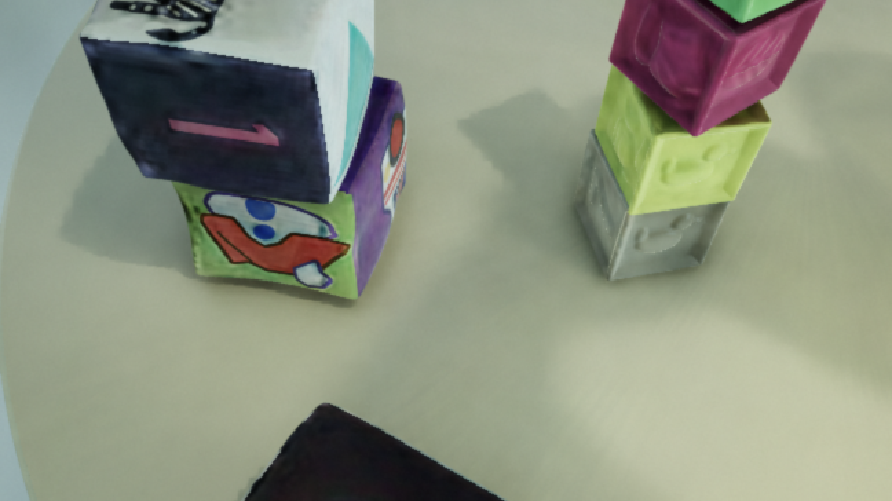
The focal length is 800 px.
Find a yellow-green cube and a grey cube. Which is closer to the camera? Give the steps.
Yellow-green cube: at (661, 161), depth ~ 34.7 cm
Grey cube: at (672, 230), depth ~ 39.5 cm
Depths: 34.7 < 39.5
Answer: yellow-green cube
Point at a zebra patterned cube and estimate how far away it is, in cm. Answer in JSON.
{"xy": [271, 75], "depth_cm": 25.6}
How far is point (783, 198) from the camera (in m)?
0.46
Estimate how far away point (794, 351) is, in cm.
39.4
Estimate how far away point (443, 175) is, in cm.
44.4
